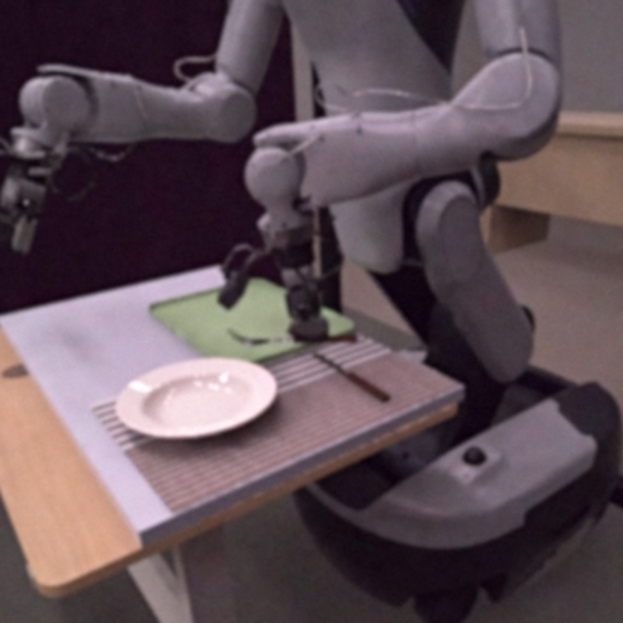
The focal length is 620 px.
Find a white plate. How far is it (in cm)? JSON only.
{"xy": [151, 408], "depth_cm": 85.0}
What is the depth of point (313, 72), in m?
2.101
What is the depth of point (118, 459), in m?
0.775
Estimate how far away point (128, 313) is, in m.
1.241
